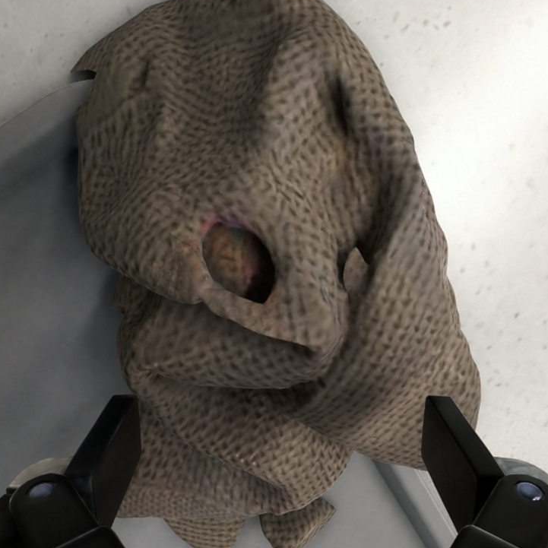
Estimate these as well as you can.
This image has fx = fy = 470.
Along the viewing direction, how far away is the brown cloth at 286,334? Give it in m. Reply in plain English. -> From the viewpoint of this photo, the brown cloth at 286,334 is 0.146 m away.
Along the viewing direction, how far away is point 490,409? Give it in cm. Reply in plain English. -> In this image, the depth of point 490,409 is roughly 25.1 cm.
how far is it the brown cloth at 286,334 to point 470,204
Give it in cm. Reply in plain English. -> The direct distance between the brown cloth at 286,334 and point 470,204 works out to 12.6 cm.
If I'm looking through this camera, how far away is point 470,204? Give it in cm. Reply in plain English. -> Point 470,204 has a depth from the camera of 22.1 cm.
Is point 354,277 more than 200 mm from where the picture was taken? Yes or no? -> No
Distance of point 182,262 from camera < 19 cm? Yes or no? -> Yes
